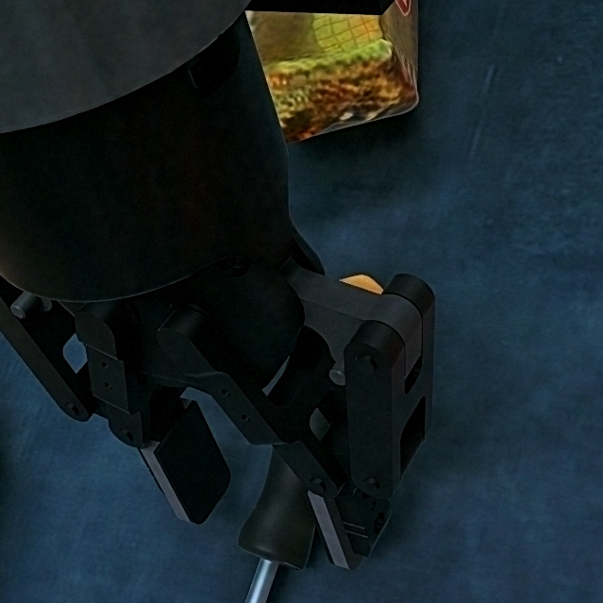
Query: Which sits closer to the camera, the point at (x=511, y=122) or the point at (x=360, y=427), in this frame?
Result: the point at (x=360, y=427)
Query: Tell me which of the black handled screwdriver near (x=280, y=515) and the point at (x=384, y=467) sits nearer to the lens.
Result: the point at (x=384, y=467)
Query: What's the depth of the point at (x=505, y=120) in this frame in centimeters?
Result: 40.5 centimetres
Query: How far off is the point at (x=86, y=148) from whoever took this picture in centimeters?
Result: 22.2 centimetres
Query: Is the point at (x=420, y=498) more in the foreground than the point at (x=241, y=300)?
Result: no
